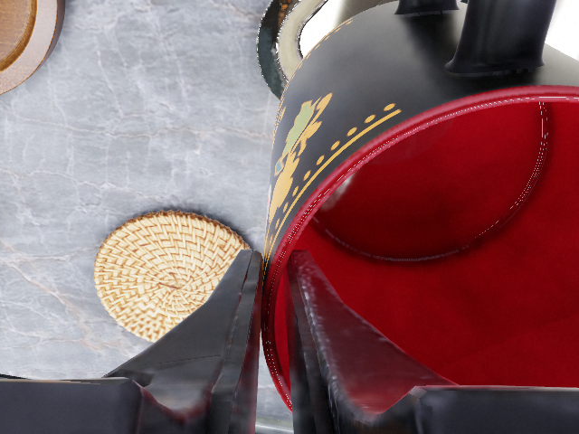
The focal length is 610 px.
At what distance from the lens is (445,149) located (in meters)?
0.221

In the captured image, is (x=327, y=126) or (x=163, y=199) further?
(x=163, y=199)

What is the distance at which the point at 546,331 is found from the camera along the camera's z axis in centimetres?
18.7

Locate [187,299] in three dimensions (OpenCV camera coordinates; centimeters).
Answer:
(-6.1, 5.0, 36.7)

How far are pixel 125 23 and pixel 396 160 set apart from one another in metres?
0.153

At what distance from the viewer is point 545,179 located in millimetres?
222

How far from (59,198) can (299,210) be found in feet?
0.837

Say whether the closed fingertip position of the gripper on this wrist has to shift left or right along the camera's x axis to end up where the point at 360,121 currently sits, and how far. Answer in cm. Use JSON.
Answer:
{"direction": "right", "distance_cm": 1.8}

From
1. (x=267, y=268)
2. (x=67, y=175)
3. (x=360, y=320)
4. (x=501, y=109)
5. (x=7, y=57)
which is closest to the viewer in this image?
(x=360, y=320)

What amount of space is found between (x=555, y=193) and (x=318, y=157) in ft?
0.398

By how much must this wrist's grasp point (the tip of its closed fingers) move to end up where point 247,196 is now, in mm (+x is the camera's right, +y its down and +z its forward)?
(-20, -16, 198)

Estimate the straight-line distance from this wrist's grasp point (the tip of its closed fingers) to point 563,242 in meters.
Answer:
0.110

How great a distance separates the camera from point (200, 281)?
0.360 m

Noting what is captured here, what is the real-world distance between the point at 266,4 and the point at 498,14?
0.193 m

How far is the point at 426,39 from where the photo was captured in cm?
15.1

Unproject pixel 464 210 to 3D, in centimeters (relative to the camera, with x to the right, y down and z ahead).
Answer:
(6.6, -0.3, 23.3)

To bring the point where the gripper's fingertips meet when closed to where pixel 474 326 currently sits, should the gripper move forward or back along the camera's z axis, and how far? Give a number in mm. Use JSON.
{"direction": "forward", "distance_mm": 62}

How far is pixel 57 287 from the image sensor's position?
1.216ft

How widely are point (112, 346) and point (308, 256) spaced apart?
0.293 metres

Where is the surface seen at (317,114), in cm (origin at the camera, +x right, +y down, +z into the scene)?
(0.7, -2.5, 15.0)

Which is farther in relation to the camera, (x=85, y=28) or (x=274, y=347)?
(x=85, y=28)

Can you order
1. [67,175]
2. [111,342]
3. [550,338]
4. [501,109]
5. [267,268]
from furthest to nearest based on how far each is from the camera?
[111,342]
[67,175]
[501,109]
[550,338]
[267,268]

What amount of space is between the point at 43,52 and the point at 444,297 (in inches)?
8.31

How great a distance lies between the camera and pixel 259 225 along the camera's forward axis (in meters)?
0.350

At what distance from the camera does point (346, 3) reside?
0.285 metres

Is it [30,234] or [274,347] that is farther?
[30,234]

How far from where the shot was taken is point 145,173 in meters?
0.331
